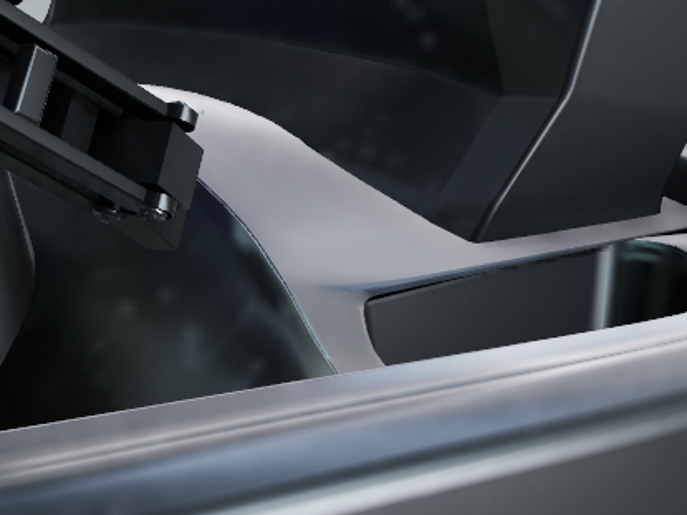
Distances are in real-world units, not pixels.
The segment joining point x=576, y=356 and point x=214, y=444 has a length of 6 inches.
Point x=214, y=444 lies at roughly 18 inches from the camera.
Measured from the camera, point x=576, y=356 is 22 inches away.
